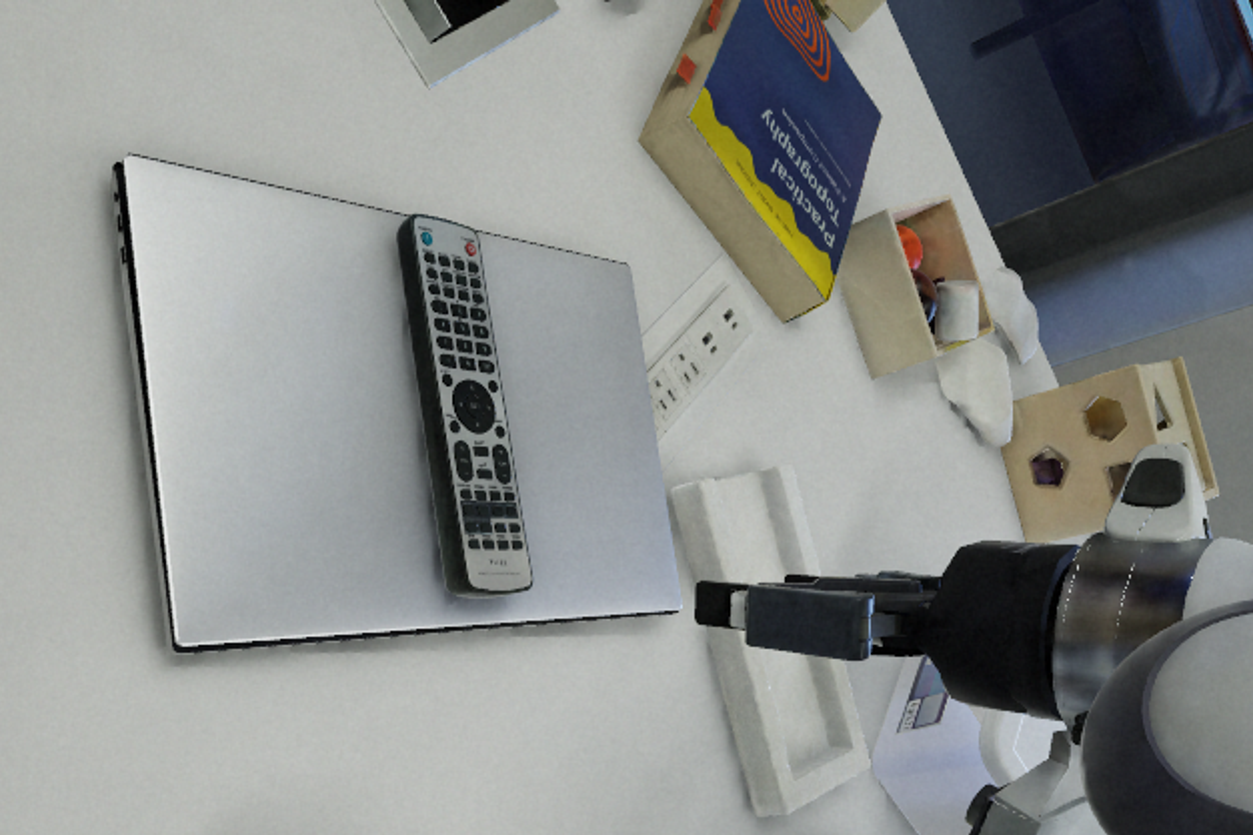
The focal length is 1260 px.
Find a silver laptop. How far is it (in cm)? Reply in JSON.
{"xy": [307, 541], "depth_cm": 60.1}
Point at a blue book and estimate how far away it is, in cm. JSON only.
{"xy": [775, 93], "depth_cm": 95.4}
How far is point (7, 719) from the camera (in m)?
0.508
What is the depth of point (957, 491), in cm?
113.0
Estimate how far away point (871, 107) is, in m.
1.070
